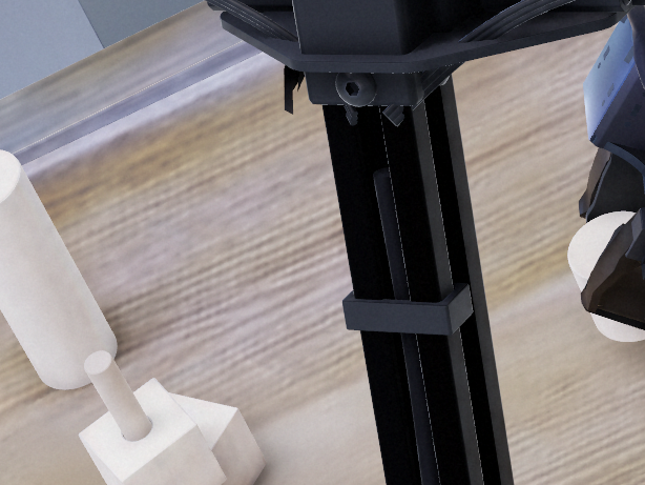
depth of the tall wooden cylinder at pixel 39,292
No need to be exact.
Answer:
1.11 meters
What distance is point 609,21 from the camera at? No need to be exact.
Answer:
0.67 meters
Which is further into the scene, the wooden stick at pixel 118,398 or point 234,127?
Answer:
Point 234,127
Is point 584,155 at less than 2 meters from the camera? Answer yes or no.
Answer:
Yes
ok so point 338,19 and point 612,49, which one is further away from the camera in this shot
Answer:
Point 612,49
distance camera point 514,291
No need to be exact.
Answer:
1.11 meters
